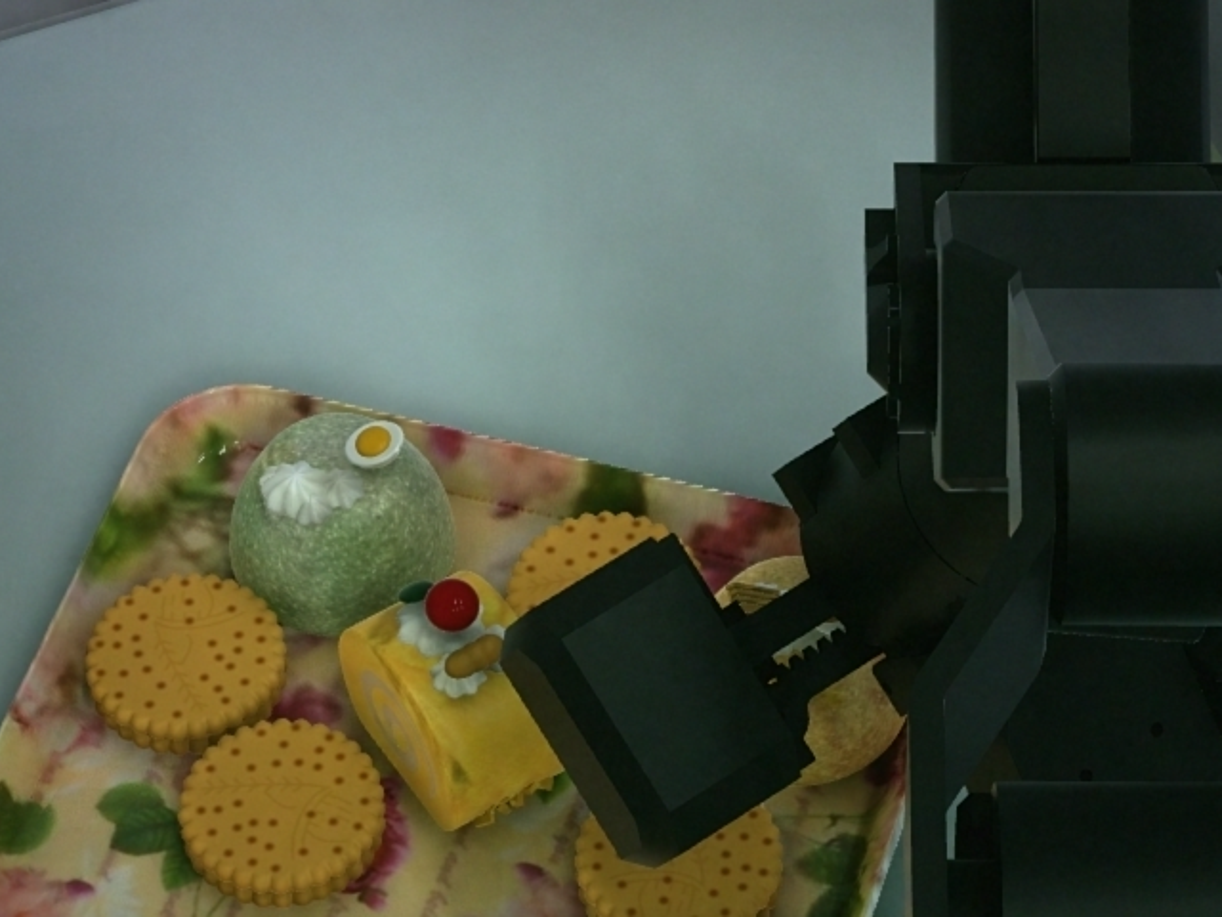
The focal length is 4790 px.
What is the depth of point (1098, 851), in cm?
65.6
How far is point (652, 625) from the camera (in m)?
1.027
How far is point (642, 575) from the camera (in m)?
1.032
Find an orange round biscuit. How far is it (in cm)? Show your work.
Position in the image: (291, 831)
Edges: (181, 831), (383, 794)
Size in pixels = sqrt((383 - 181)^2 + (831 - 794)^2) = 205 px
Physical size ≈ 4.8 cm
Distance = focal length * physical size / size in pixels = 4790 * 4.8 / 205 = 112.2 cm
